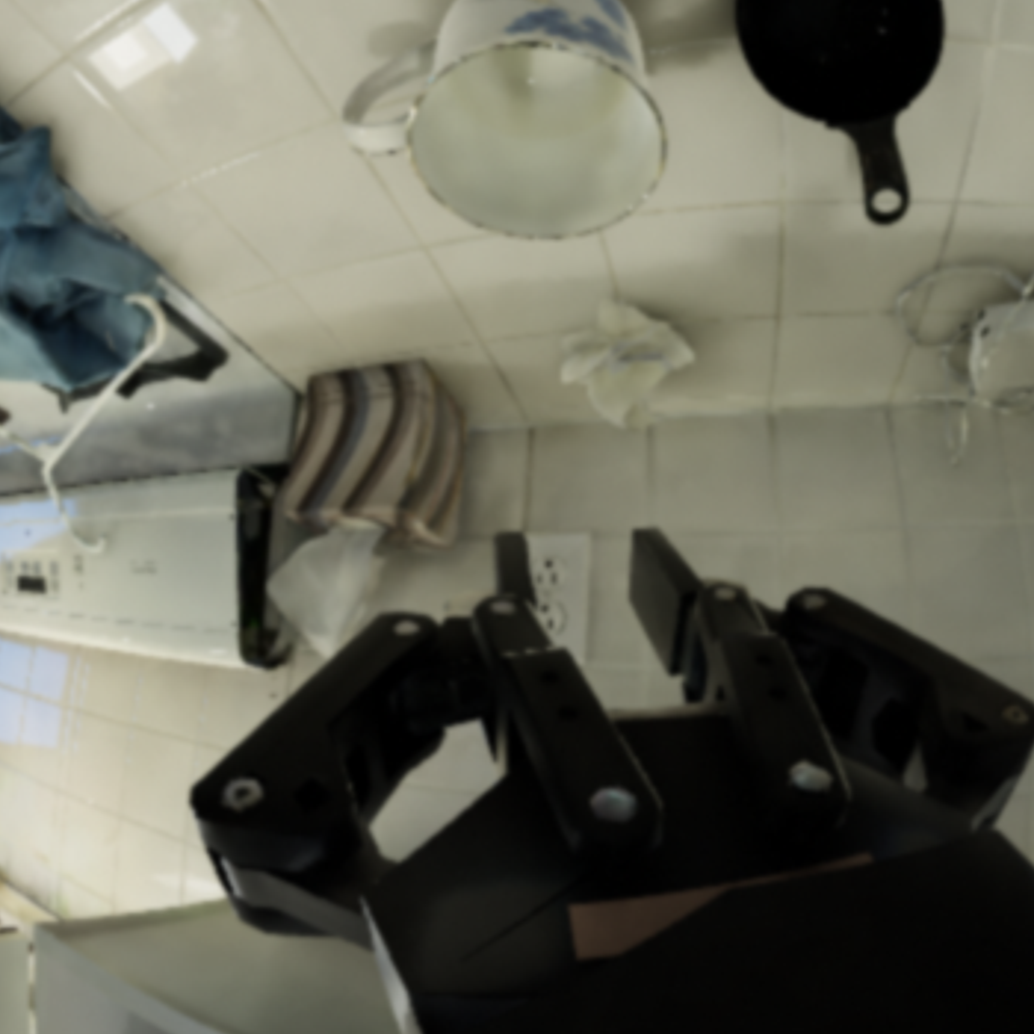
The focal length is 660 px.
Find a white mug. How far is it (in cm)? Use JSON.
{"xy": [506, 69], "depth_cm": 25.2}
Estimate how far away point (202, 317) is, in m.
0.509
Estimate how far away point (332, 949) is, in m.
0.381
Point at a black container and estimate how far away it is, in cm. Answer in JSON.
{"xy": [861, 57], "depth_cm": 19.8}
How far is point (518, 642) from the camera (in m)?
0.109
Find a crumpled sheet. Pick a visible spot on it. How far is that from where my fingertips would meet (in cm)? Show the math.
Where the fingertips would meet: pixel (576, 563), depth ≈ 16.8 cm
Crumpled sheet: pixel (613, 370), depth ≈ 46.9 cm
Forward = object depth − fingertip depth = 46.9 − 16.8 = 30.1 cm
Right of the fingertips ≈ 8.7 cm
Down from the fingertips ≈ -12.2 cm
Distance = √(forward² + right² + down²) = √(30.1² + 8.7² + (-12.2)²) = 33.6 cm
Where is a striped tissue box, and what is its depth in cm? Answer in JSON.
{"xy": [391, 447], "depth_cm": 49.8}
